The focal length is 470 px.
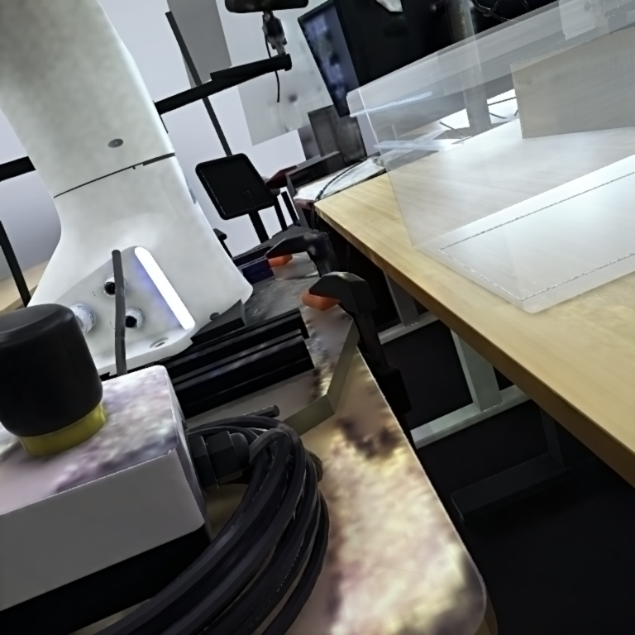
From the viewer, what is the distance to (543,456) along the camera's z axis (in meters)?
1.101

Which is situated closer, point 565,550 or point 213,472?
point 213,472

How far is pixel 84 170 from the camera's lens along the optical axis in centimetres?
35.9

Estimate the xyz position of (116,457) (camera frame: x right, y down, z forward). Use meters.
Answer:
(-0.066, 0.046, 0.155)

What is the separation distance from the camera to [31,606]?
15.2 cm

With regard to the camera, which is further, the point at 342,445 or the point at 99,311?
the point at 99,311

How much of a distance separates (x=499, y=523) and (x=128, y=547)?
112.6 centimetres

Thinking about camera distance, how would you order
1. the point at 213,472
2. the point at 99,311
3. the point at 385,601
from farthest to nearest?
1. the point at 99,311
2. the point at 213,472
3. the point at 385,601

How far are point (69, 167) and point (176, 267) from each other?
0.106 m

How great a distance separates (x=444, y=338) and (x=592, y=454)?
891 mm

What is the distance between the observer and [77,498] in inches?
5.73

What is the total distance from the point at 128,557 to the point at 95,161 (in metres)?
0.301

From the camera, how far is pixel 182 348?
379 millimetres

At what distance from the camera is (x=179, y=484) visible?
0.515 ft

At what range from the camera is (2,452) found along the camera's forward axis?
169 mm

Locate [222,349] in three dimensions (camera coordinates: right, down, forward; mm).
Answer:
(-74, 25, 365)

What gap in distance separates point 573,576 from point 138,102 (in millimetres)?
1090

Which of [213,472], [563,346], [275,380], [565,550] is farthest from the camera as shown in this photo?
[565,550]

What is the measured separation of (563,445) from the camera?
1024 millimetres

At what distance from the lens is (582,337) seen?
0.802 feet

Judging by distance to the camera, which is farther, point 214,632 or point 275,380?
point 275,380

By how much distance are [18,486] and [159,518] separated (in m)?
0.045

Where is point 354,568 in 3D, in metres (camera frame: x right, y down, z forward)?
(0.015, 0.101, 0.191)
